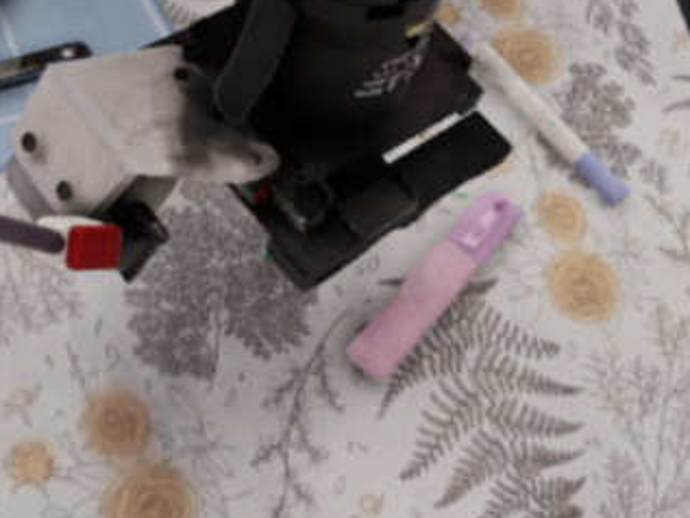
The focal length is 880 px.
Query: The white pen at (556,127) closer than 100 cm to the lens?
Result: yes
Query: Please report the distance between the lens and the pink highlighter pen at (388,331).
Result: 40.7 cm, roughly.
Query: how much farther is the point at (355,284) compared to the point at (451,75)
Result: Close to 12.2 cm.
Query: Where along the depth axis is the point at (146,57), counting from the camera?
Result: That's 28.8 cm.
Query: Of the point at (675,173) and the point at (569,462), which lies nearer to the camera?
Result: I'd say the point at (569,462).
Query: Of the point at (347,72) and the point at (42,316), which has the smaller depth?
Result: That would be the point at (347,72).
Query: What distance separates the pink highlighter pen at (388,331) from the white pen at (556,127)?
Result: Somewhere around 15.9 cm.
